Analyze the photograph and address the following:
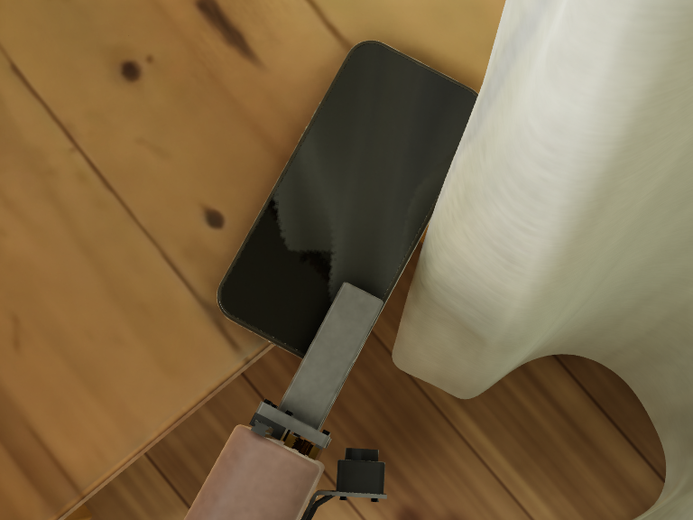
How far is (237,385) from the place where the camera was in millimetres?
1246

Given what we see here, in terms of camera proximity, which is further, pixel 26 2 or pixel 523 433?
pixel 523 433

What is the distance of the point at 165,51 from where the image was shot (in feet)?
2.362

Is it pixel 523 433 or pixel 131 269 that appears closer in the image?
pixel 131 269

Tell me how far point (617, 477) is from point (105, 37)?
721 millimetres

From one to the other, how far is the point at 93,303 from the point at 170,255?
4.8 cm

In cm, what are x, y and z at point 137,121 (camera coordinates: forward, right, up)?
(71.4, -11.5, 7.6)

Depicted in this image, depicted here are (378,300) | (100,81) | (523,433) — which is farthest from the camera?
(523,433)

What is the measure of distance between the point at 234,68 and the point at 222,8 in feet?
0.115

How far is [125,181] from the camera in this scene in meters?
0.709

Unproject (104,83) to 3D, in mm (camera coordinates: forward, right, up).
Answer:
(718, -134, 97)

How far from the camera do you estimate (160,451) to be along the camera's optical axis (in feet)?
4.060

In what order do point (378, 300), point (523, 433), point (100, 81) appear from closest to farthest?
point (378, 300)
point (100, 81)
point (523, 433)

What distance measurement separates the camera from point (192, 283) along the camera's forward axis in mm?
701

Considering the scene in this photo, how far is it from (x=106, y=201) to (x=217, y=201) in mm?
60

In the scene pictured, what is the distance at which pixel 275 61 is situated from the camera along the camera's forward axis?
0.719 meters

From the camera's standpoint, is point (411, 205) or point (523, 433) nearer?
point (411, 205)

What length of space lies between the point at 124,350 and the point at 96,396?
0.029 meters

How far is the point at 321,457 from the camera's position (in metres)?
1.236

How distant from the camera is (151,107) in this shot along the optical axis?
715mm

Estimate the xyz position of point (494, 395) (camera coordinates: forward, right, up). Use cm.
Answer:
(124.3, 14.2, -13.0)

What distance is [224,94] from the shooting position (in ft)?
2.350

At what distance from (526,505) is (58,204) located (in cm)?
66.8
